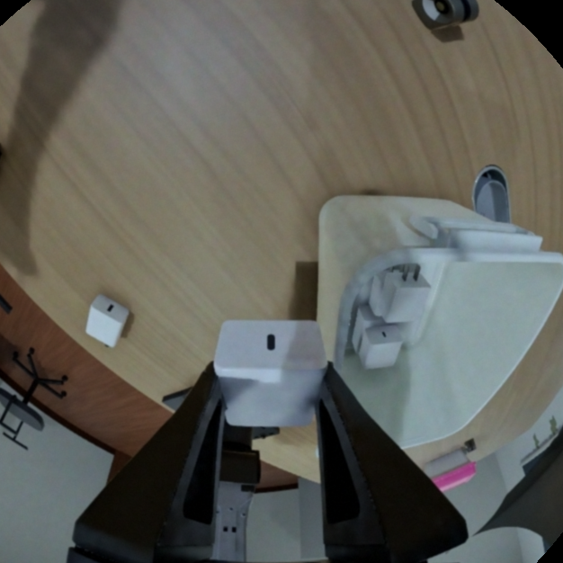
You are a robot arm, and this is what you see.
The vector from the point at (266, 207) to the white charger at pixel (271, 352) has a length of 17 cm.
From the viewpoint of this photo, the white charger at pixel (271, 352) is 9 cm away.
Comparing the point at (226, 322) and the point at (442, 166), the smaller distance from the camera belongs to the point at (226, 322).
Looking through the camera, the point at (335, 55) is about 16 cm away.
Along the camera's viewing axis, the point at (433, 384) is 28 cm out.
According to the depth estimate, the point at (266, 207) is 23 cm from the camera.
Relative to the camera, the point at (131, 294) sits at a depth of 28 cm.
